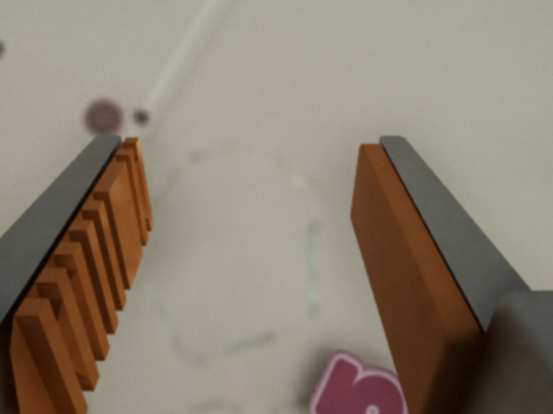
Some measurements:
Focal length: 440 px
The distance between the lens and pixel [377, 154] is 65 mm.
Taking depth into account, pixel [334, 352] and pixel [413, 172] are 61 mm apart.
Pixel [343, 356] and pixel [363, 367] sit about 6 mm from each other.
